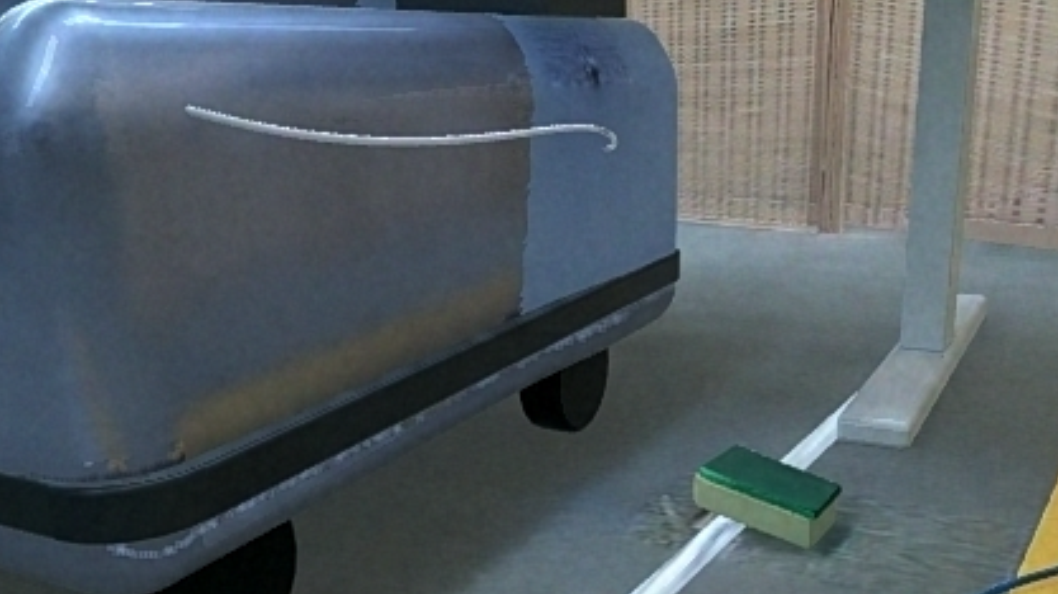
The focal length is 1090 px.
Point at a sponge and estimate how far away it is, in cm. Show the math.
Pixel: (752, 478)
Opposite edges: (700, 469), (834, 520)
Size in the image = √((834 − 700)² + (520 − 469)²) = 143 px
Real size ≈ 11.3 cm
Depth = focal length × real size ÷ size in the image = 1090 × 11.3 ÷ 143 = 86.1 cm
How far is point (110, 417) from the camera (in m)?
0.511
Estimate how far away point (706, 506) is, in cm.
85.8
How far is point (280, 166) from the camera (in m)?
0.576
